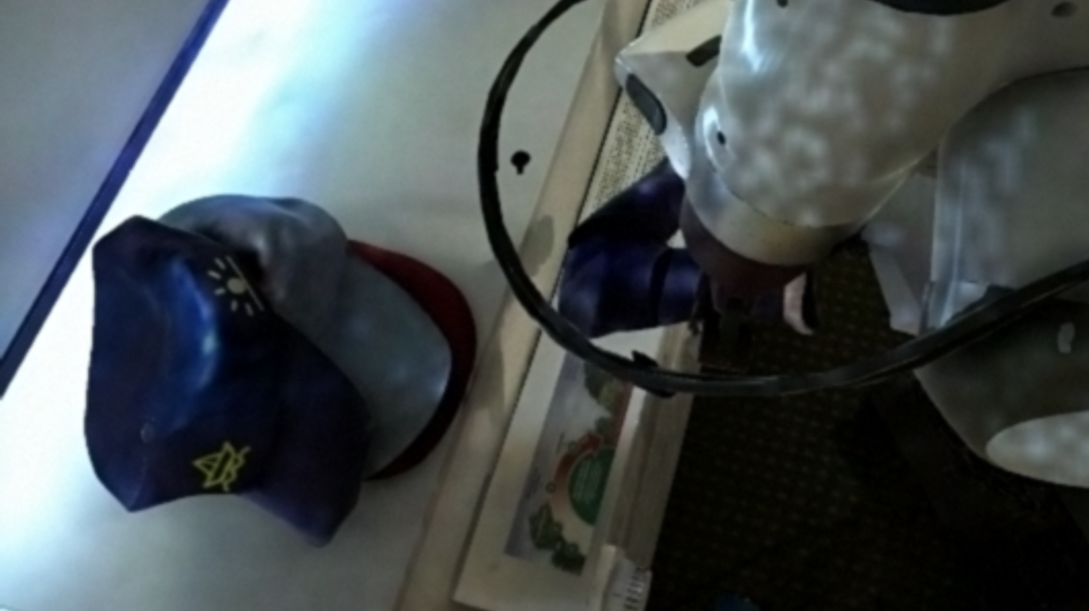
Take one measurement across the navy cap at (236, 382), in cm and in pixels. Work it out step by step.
Actual span ≈ 20.0 cm
Opposite edges: (90, 355), (368, 407)
Apparent span = √((368 − 90)² + (407 − 355)²) = 283 px
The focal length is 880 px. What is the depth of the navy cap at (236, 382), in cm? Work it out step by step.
Depth = focal length × actual span ÷ apparent span = 880 × 20.0 ÷ 283 = 62.2 cm
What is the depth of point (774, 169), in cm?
31.7
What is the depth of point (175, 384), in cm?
57.8
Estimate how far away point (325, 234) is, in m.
0.697
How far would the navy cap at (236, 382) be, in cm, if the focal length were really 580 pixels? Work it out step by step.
Depth = focal length × actual span ÷ apparent span = 580 × 20.0 ÷ 283 = 41.0 cm
